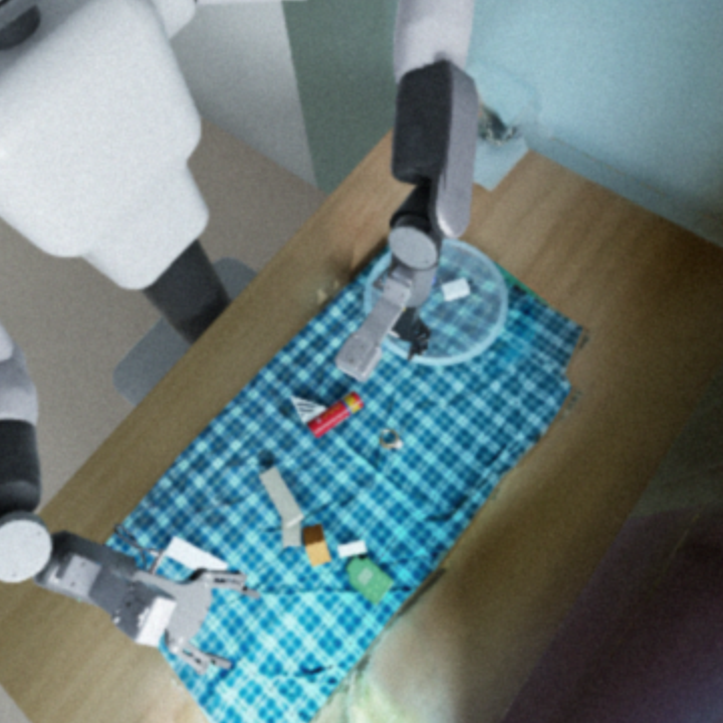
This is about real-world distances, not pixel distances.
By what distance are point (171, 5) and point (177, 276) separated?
0.397 m

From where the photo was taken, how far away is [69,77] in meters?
0.530

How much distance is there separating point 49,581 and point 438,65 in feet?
2.201

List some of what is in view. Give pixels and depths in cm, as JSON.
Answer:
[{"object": "beige block", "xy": [276, 485], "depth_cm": 87.1}, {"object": "green case", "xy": [376, 589], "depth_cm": 82.0}, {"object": "red candy tube", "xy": [354, 404], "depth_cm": 89.8}, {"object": "white block", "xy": [183, 551], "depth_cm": 85.2}]

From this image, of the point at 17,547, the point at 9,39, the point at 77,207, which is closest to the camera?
the point at 9,39

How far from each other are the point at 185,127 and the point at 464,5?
34.6 centimetres

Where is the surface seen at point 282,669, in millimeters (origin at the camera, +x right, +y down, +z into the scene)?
(-108, 414, 805)

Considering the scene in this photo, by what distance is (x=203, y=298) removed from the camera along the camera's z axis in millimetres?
1005

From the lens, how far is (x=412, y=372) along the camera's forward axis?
3.084ft

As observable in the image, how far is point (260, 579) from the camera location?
845 millimetres

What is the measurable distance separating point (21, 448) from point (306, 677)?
47.3 cm

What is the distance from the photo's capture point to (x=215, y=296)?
1042 millimetres

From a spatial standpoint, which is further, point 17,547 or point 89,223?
point 89,223

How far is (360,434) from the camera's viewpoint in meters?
0.909

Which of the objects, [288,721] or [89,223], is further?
[288,721]

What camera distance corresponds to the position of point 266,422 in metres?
0.923

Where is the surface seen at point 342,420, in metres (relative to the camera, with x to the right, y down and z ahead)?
(-0.030, 0.090, 0.903)

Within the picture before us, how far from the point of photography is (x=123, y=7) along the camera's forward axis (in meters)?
0.543
